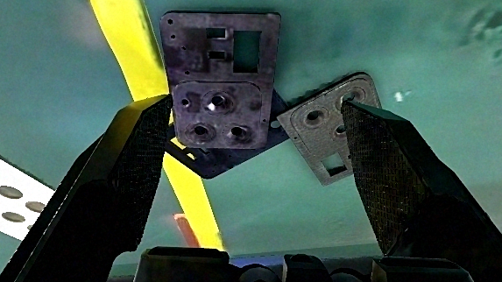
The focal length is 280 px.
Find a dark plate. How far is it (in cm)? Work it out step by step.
Location: (240, 111)
Opposite edges: (167, 78), (273, 80)
Apparent size = √((273 − 167)² + (80 − 78)²) = 106 px
Actual size ≈ 5.0 cm
Distance from the camera = focal length × actual size ÷ apparent size = 280 × 5.0 ÷ 106 = 13.2 cm
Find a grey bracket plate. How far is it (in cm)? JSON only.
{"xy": [321, 132], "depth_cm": 15.4}
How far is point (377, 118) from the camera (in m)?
0.080
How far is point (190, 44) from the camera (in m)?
0.120
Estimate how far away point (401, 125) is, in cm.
7.4
